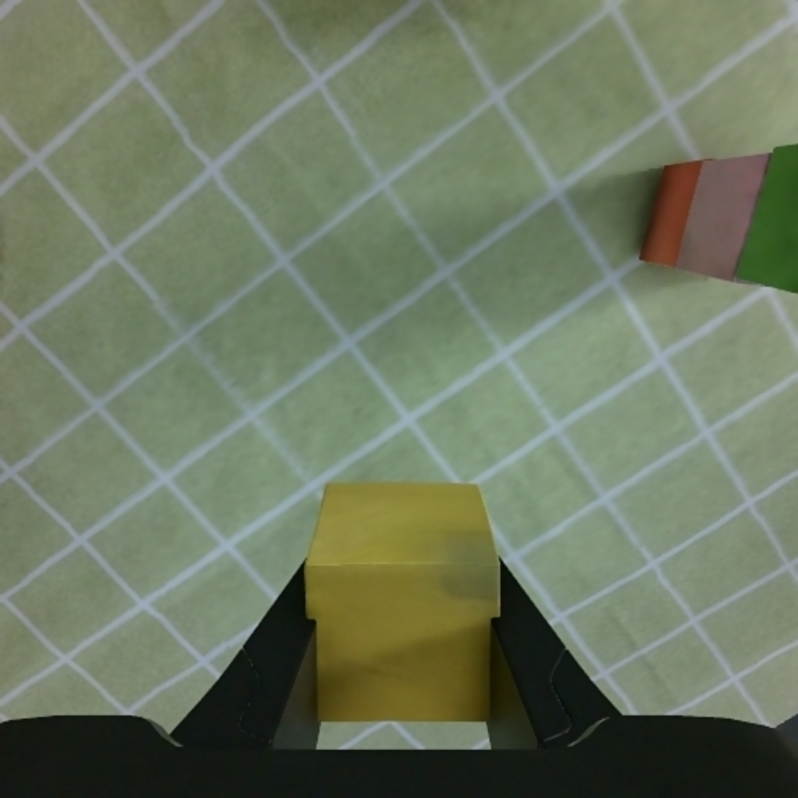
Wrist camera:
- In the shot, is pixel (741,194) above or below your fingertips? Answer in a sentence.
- Pixel (741,194) appears above the fingertips in the shot.
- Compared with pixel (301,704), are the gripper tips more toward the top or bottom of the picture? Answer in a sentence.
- The gripper tips are closer to the top edge than pixel (301,704).
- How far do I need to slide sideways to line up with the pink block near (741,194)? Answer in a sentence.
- To be in line with the pink block near (741,194), the fingertips should slide 9.4 centimeters right.
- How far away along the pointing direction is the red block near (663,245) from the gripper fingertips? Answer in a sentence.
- In the pointing direction, the distance still to close between the jaws and the red block near (663,245) is 11.0 centimeters.
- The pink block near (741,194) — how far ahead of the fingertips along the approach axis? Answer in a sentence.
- The gripper's remaining advance to be level with the pink block near (741,194) is 7.5 centimeters.
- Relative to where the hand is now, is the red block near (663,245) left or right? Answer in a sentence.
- The red block near (663,245) is positioned to the gripper's right.
